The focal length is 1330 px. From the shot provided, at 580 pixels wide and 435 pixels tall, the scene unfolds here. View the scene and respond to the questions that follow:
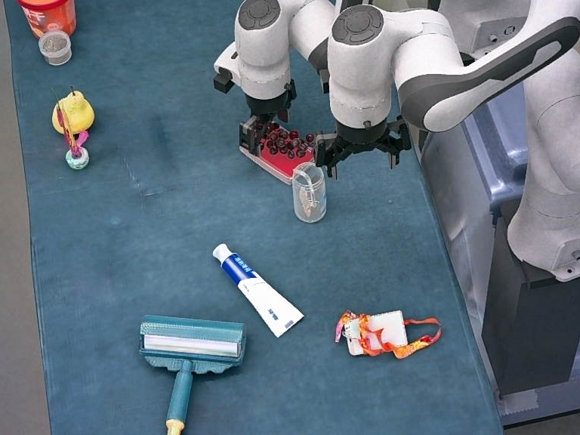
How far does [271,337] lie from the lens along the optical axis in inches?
88.95

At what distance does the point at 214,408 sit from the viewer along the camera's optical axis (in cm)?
219.1

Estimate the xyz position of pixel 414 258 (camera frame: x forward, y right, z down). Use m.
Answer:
(2.331, 0.219, 0.072)

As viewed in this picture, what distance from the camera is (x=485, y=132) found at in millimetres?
2505

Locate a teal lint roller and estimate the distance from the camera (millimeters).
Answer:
(155,350), 2220 millimeters

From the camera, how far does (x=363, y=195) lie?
2.411 meters

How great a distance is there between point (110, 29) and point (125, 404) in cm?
82.9

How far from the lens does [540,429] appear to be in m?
2.945

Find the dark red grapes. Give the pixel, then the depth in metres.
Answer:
[273,149], 2.423 metres

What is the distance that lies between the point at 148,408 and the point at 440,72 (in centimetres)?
79.4

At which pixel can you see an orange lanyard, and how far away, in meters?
(383, 334), 2.228 meters

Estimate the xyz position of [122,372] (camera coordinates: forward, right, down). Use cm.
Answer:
(223.7, -28.0, 26.0)

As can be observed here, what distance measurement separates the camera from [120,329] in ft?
7.490

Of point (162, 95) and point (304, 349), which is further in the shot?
point (162, 95)

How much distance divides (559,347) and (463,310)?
349mm

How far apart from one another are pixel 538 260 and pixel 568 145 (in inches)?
13.86

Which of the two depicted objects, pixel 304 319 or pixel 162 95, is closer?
pixel 304 319

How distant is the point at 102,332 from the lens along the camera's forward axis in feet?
7.485

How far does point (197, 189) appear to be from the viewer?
2437mm

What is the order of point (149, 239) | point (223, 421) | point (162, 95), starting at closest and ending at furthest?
point (223, 421)
point (149, 239)
point (162, 95)
